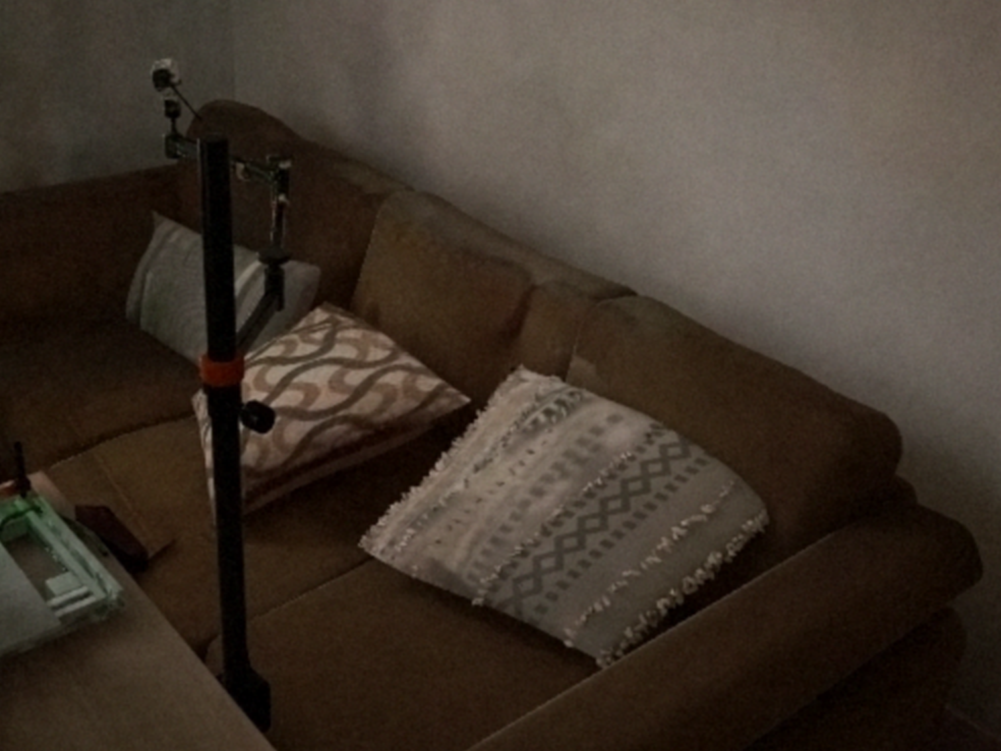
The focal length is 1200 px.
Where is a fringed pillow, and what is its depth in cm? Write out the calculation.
Pixel: (558, 554)
Edges: (441, 454), (705, 579)
Apparent size = √((705 − 441)² + (579 − 454)²) = 292 px
Physical size ≈ 52.3 cm
Depth = focal length × physical size ÷ apparent size = 1200 × 52.3 ÷ 292 = 214.9 cm
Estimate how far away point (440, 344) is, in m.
2.500
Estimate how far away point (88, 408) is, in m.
2.581
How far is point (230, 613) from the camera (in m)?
1.489
